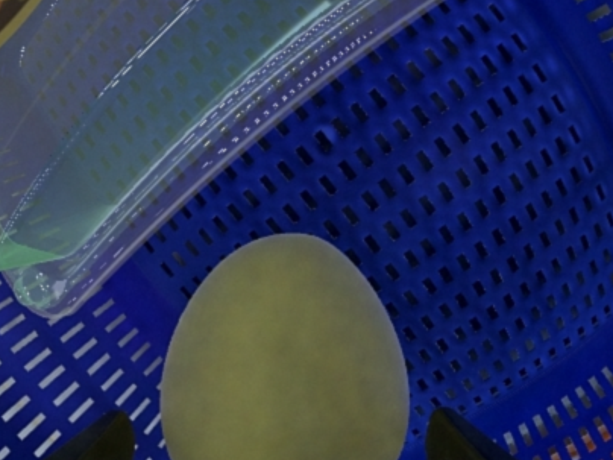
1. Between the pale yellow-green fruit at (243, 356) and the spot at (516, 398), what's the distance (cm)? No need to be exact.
Somewhere around 13 cm.
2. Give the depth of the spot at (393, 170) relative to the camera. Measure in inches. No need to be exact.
Roughly 4 in from the viewpoint.
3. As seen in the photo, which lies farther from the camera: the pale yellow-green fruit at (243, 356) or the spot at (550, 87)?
The spot at (550, 87), I'd say.
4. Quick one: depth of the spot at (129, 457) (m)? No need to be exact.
About 0.08 m from the camera.
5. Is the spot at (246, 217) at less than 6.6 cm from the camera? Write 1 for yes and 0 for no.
0
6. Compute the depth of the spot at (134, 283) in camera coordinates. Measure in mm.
136 mm, roughly.
